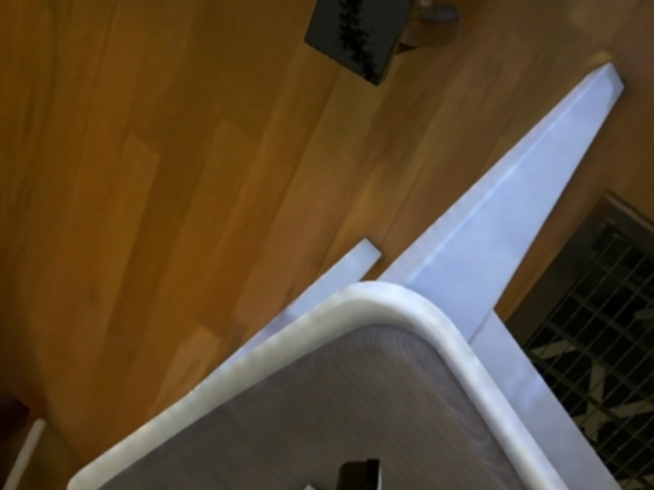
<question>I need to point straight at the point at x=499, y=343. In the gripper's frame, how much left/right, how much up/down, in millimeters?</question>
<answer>In the tool frame, pointing the fingers straight at the point at x=499, y=343 calls for a shift of 15 millimeters right and 74 millimeters down.</answer>
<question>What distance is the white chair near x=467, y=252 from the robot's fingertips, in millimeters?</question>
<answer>It measures 362 millimeters.</answer>
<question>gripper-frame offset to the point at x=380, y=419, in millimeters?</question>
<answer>The fingertips will meet the point at x=380, y=419 after a gripper-frame move of 54 millimeters left, 96 millimeters down and 278 millimeters forward.</answer>
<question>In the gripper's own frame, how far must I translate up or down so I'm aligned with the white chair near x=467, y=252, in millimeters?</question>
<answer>You'd move 22 millimeters down.</answer>
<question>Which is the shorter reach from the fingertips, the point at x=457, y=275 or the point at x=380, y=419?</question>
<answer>the point at x=380, y=419</answer>
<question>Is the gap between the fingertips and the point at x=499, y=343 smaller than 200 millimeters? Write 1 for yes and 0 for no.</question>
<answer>0</answer>
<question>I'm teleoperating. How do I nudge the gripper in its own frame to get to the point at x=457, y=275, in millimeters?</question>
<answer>Move the gripper 10 millimeters left, 33 millimeters down and 344 millimeters forward.</answer>
